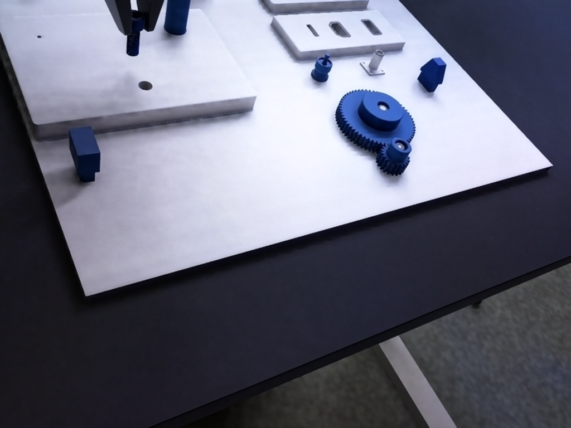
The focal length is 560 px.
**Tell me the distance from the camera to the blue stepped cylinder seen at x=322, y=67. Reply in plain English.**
Close to 444 mm.

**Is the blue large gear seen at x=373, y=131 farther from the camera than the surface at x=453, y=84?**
no

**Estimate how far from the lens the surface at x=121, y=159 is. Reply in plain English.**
Estimated at 348 mm.

